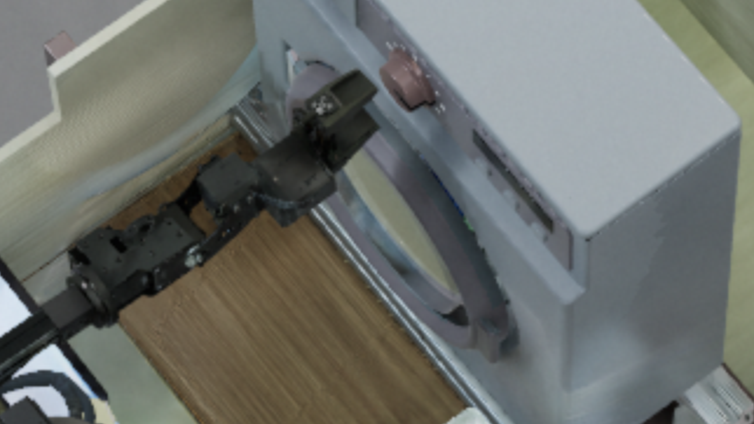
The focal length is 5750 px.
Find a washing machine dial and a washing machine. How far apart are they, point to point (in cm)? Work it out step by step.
Washing machine dial: at (420, 90), depth ~ 404.7 cm
Washing machine: at (645, 144), depth ~ 397.0 cm
Difference in the image plane ~ 15.4 cm
Depth difference = 404.7 - 397.0 = 7.7 cm
Total distance = sqrt(difference in the image plane**2 + depth difference**2) = sqrt(15.4**2 + 7.7**2) = 17.2 cm
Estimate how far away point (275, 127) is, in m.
4.455
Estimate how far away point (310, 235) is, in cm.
447.7
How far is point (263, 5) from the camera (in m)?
4.262
